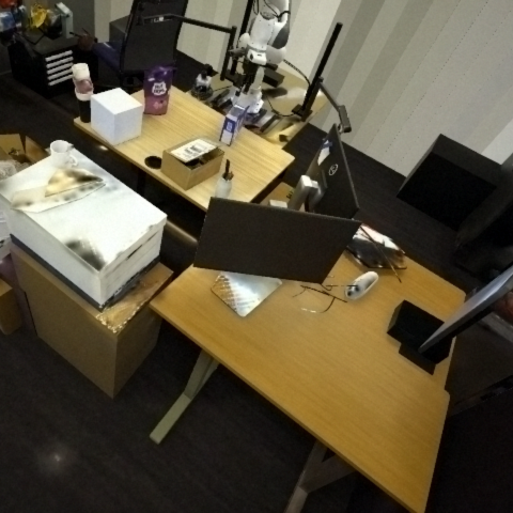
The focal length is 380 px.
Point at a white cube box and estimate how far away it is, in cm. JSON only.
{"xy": [113, 117], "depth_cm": 164.2}
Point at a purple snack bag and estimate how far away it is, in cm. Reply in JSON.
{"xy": [158, 74], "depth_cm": 185.8}
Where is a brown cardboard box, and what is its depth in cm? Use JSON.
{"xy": [199, 148], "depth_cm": 168.1}
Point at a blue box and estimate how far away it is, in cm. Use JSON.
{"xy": [232, 130], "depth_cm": 189.2}
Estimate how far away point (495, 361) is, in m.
1.71
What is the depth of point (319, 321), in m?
1.52
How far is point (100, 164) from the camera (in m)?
2.94
